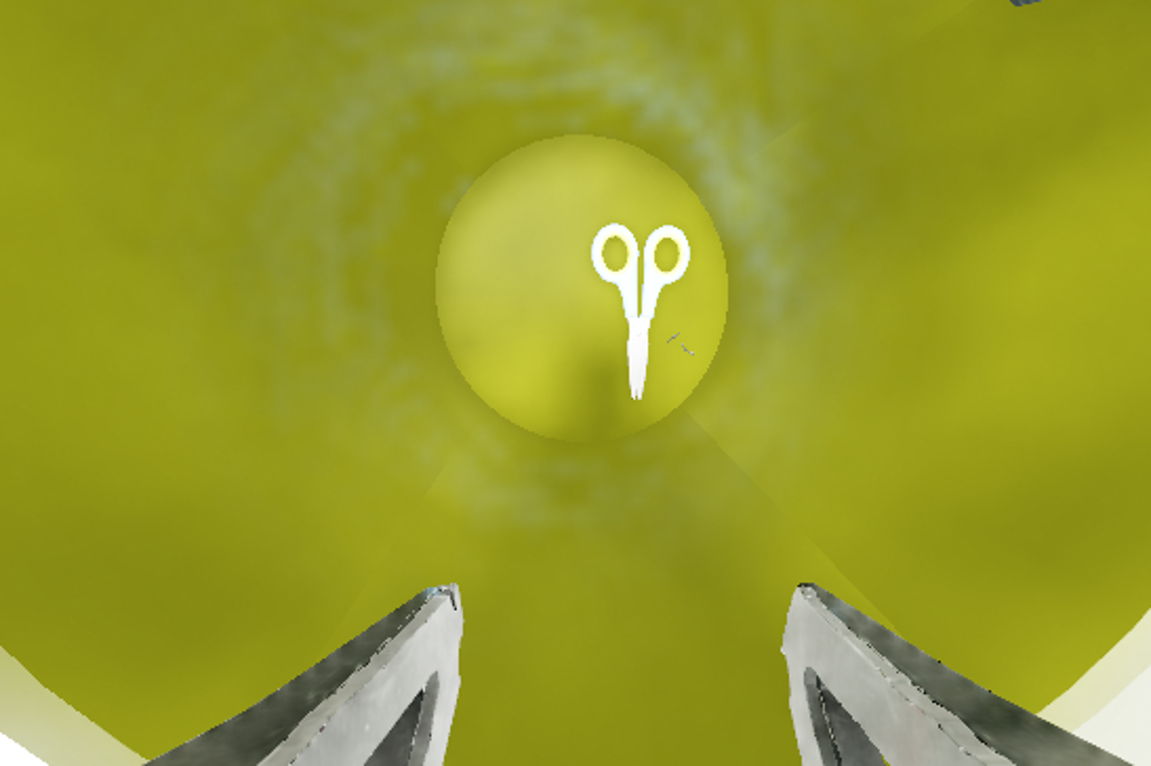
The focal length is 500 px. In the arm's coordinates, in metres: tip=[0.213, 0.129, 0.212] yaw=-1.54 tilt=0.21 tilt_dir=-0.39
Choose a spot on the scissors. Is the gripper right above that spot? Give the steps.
Scissors: at (628, 293)
Where the gripper would land: (583, 371)
Gap right in the image ≈ 0.032 m
Gap up in the image ≈ 0.055 m
Image right, in the arm's axes = (cos(yaw), sin(yaw)) = (cos(-1.54), sin(-1.54)) = (0.031, -1.000)
Image up, in the arm's axes = (-sin(yaw), cos(yaw)) = (1.000, 0.031)
Move = gap right × image right + gap up × image up = 0.032 × (0.031, -1.000) + 0.055 × (1.000, 0.031) = (0.056, -0.030) m
New position = tip + move = (0.213, 0.129) + (0.056, -0.030) = (0.269, 0.099) m
Length of the move = √(0.056² + (-0.030)²) = 0.064 m
Lined up (within 0.02 m)? 0.064 ≥ 0.02, so no
